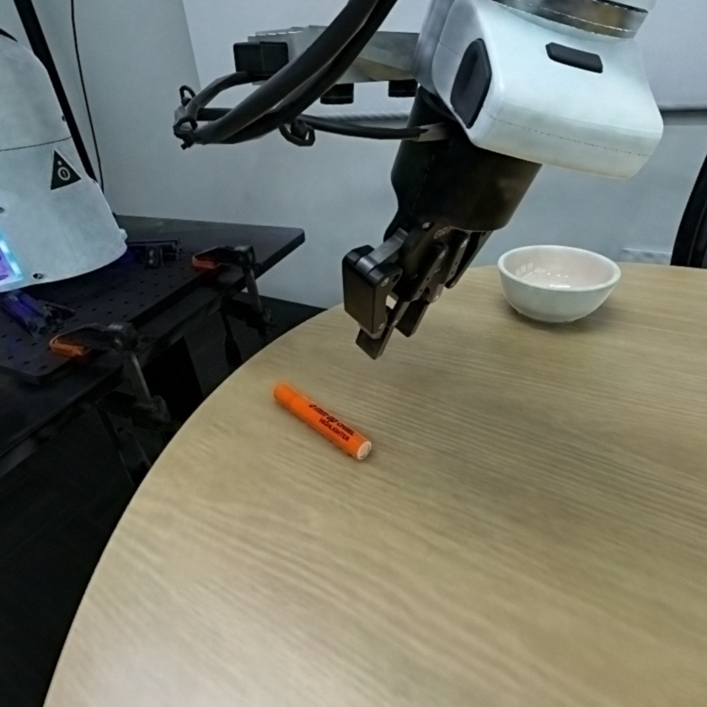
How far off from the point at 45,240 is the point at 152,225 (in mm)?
343

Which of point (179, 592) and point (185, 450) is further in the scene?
point (185, 450)

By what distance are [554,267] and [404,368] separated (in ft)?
0.884

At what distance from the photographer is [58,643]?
0.925 metres

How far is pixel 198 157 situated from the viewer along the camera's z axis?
1753 mm

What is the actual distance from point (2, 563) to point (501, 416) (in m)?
1.331

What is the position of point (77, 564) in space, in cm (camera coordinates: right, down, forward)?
(-70.2, 53.2, 107.1)

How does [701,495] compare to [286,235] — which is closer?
[701,495]

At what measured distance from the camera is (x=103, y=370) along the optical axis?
1.338 feet

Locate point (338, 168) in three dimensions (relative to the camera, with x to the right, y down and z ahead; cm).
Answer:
(-5.7, -66.3, 150.0)

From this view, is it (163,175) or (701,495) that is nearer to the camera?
(701,495)

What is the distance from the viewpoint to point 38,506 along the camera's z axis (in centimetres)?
121.7

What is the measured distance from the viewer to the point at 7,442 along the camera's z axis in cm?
33.3

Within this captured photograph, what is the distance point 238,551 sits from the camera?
0.305 m

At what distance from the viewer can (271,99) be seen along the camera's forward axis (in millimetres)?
95

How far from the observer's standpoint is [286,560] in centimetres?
29.8

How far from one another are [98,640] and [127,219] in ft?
2.558
